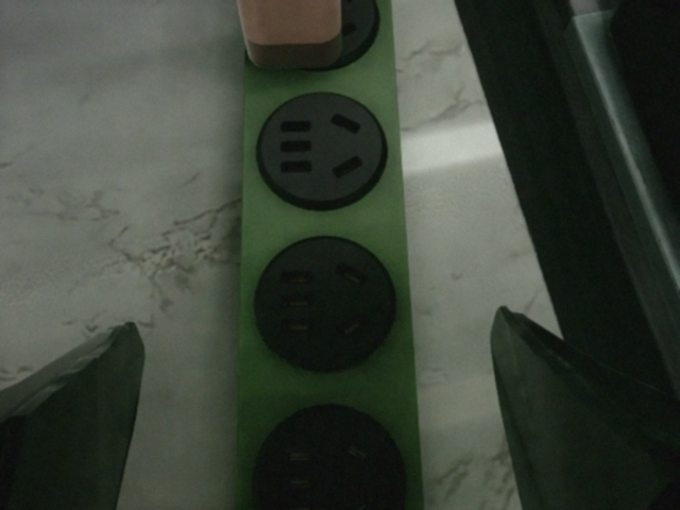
Query: How far does pixel (x=80, y=315) lie from the point of view of this shot in meters?
Result: In camera coordinates, pixel (x=80, y=315) has a depth of 0.209 m.
Query: Compared with pixel (x=34, y=460), is pixel (x=104, y=179) closer to the camera? Answer yes or no.
Result: No
Query: Need depth of pixel (x=411, y=14) from the camera. Give it in meters.
Result: From the lens, pixel (x=411, y=14) is about 0.245 m away.
Query: If I'm looking through this camera, how far away is pixel (x=208, y=221) in meters?
Result: In camera coordinates, pixel (x=208, y=221) has a depth of 0.219 m.
Query: how far pixel (x=411, y=14) from pixel (x=80, y=315)
Give it in meters.
Result: As the crow flies, pixel (x=411, y=14) to pixel (x=80, y=315) is 0.153 m.
Query: what depth is pixel (x=123, y=172) at
Give it in meters.
Result: The camera is separated from pixel (x=123, y=172) by 0.225 m.
Query: Could you estimate how far pixel (x=132, y=204) is from the camera in meters?
Result: Along the camera's viewing axis, pixel (x=132, y=204) is 0.221 m out.
